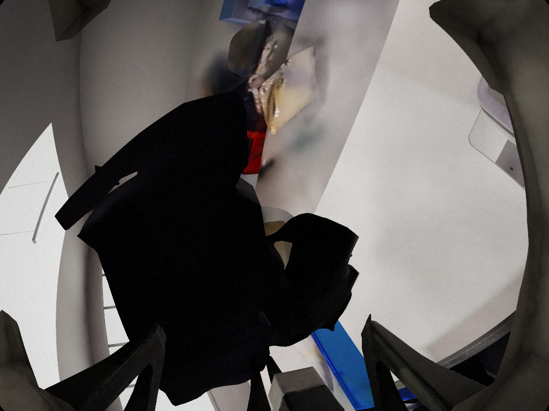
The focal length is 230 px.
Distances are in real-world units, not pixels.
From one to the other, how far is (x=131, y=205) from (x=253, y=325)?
0.433 ft

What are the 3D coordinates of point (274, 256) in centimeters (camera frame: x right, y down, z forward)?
(0.0, 5.8, 26.6)

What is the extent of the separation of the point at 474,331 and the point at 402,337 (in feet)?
0.572

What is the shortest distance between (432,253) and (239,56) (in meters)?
1.684

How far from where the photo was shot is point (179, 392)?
226 millimetres

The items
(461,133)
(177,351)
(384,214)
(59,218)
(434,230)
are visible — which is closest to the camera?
(59,218)

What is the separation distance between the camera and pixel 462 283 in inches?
11.77

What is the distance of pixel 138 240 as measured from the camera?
0.113 meters

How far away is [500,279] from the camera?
0.777 feet

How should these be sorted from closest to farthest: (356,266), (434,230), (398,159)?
(434,230) < (398,159) < (356,266)

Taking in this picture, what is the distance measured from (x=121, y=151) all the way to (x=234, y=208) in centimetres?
5.9

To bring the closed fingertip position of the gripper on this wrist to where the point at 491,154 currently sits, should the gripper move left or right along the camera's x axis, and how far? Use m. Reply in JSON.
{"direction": "right", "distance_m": 0.339}

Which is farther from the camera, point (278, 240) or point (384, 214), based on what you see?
point (384, 214)

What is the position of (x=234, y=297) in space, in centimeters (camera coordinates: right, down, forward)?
(-2.6, 5.9, 14.2)

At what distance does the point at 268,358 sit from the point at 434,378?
207 millimetres

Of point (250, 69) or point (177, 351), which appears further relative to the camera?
point (250, 69)

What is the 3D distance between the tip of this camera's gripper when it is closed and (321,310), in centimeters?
30.9

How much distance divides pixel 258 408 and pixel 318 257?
8.55 inches

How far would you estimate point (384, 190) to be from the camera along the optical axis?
442 millimetres

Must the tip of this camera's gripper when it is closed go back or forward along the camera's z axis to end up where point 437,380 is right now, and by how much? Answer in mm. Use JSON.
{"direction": "back", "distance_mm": 47}

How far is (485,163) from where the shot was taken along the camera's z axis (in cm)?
25.6

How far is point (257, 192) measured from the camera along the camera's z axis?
100.9 cm

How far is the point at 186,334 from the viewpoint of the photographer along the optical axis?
158mm

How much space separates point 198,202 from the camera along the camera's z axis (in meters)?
0.108

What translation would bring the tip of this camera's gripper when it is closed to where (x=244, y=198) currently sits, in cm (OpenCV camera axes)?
(-1.0, -6.2, 2.0)

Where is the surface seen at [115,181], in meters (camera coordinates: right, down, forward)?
(-0.068, -0.010, 0.084)

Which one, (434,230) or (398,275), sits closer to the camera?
(434,230)
